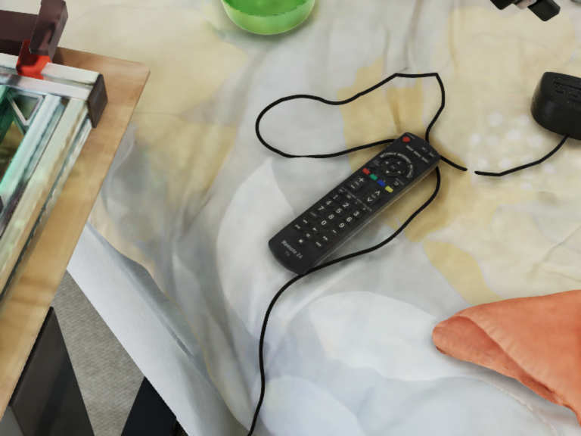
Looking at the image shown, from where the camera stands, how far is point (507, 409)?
3.136 ft

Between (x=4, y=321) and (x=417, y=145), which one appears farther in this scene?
(x=417, y=145)

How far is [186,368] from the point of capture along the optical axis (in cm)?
134.1

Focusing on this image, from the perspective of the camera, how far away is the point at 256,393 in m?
1.10

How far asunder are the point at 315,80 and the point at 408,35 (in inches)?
5.17

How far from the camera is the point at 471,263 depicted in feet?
3.46

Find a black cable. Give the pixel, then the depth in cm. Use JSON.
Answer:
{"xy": [422, 74], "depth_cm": 111.3}

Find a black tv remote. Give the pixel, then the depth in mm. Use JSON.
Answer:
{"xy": [303, 246], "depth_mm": 1041}

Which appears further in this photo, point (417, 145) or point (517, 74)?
point (517, 74)

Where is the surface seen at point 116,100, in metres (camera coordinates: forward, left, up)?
(1.045, 0.171, 0.116)

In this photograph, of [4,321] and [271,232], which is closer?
[4,321]

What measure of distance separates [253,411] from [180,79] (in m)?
0.38

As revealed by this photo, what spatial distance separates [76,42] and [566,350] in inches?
26.44

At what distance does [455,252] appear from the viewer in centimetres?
106.3

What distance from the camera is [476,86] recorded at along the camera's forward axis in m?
1.19

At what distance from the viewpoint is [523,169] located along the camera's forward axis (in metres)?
1.13

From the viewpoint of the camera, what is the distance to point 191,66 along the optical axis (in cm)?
120.5

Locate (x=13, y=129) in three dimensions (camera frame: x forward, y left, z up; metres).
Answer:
(1.021, 0.266, 0.085)

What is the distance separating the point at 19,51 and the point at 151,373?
64.2cm
